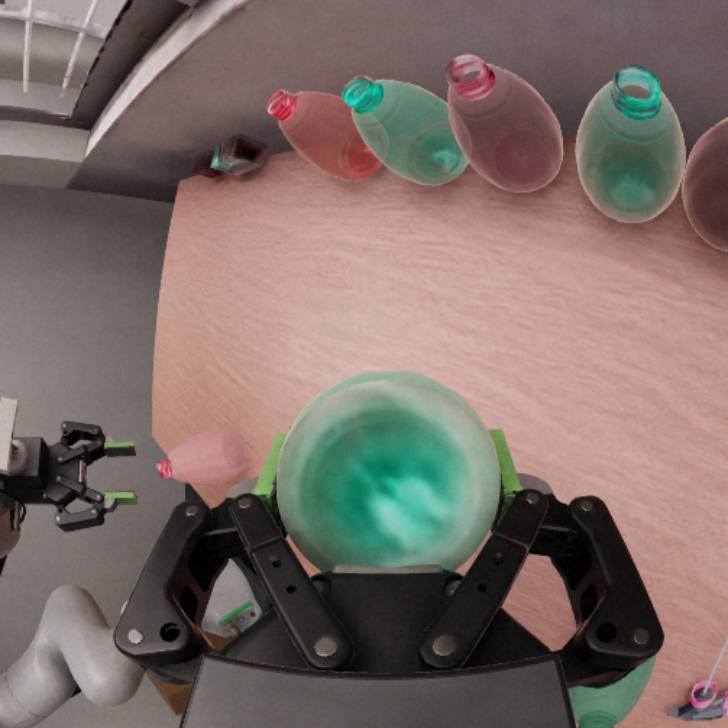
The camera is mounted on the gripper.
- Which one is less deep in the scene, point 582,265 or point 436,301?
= point 582,265
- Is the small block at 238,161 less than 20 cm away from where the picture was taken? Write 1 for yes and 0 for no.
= 0
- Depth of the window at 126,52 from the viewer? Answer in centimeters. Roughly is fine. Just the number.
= 35
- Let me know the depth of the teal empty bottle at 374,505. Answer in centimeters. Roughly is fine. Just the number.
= 11
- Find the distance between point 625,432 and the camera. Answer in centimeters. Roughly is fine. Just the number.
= 24
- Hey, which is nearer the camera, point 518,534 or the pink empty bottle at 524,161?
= point 518,534
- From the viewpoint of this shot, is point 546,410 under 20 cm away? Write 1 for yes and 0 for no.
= 0
